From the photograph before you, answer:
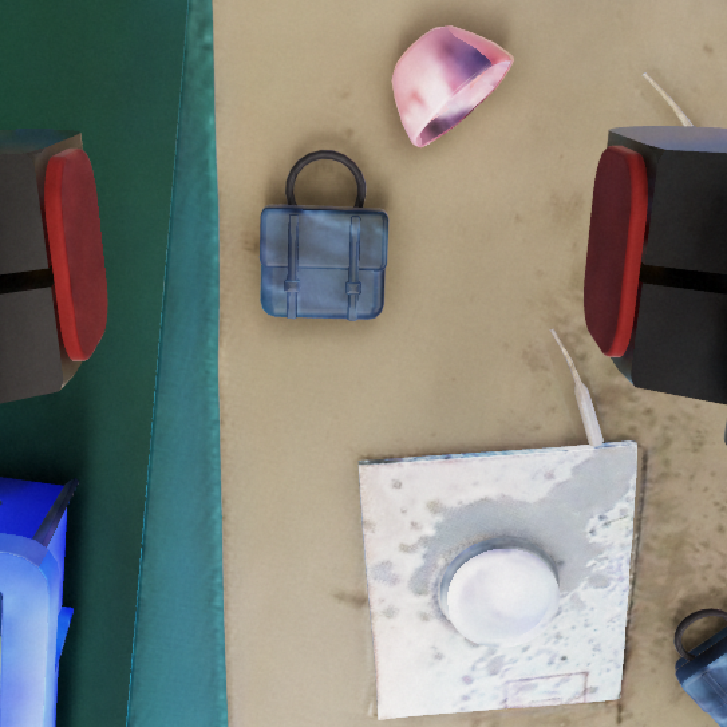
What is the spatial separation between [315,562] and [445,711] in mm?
90

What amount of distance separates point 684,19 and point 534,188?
6.7 cm

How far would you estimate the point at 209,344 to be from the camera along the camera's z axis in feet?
0.99

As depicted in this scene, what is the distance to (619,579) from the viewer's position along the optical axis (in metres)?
0.33

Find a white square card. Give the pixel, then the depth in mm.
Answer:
(467, 504), 320 mm

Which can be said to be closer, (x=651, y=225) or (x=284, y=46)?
(x=651, y=225)

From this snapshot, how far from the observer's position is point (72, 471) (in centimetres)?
34.5

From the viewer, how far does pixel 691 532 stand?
332mm

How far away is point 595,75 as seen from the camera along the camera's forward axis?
0.899ft

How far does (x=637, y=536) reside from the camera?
0.33 m

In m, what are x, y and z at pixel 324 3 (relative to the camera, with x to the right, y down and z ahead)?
(-0.012, -0.111, 0.264)

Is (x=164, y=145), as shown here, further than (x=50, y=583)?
Yes

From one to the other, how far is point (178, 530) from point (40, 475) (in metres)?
0.07

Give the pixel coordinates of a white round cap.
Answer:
(517,587)

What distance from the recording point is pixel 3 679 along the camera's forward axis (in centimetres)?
28.6

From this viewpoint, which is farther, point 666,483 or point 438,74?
point 666,483

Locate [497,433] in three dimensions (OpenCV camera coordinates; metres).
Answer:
(0.050, 0.026, 0.315)

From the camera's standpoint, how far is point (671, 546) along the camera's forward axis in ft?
1.10

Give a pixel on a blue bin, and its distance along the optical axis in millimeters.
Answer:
(30, 534), 306 millimeters

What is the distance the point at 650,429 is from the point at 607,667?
106 mm
